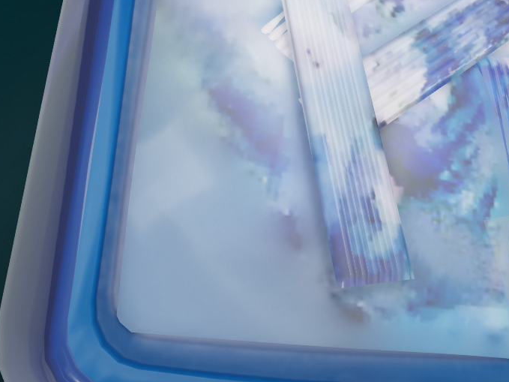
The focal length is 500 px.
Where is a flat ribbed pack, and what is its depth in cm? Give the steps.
Pixel: (444, 60)
Edges: (427, 15), (465, 70)
Size in pixels = √((465 - 427)² + (70 - 15)²) = 67 px
Physical size ≈ 5.2 cm
Depth = focal length × physical size / size in pixels = 500 × 5.2 / 67 = 38.8 cm
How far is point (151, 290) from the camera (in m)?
0.323
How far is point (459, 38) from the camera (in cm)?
39.1
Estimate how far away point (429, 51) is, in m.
0.384
